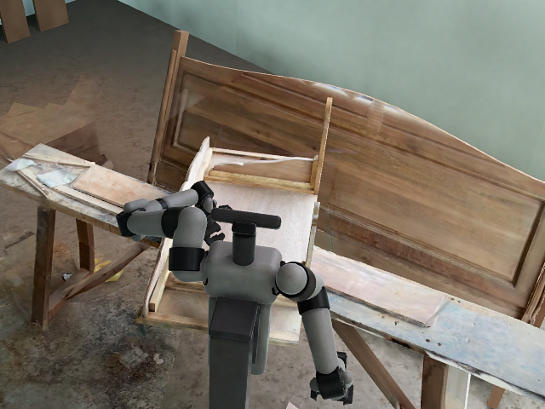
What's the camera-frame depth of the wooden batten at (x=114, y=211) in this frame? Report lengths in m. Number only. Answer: 2.92
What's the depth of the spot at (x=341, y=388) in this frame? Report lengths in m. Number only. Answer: 2.01
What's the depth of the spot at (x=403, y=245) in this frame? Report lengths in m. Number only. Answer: 3.32
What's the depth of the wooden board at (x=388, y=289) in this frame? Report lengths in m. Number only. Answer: 2.67
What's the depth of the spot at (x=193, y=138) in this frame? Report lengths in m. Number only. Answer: 3.70
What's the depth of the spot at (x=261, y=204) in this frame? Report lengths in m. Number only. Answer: 2.99
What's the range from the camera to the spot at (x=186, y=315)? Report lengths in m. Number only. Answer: 2.49
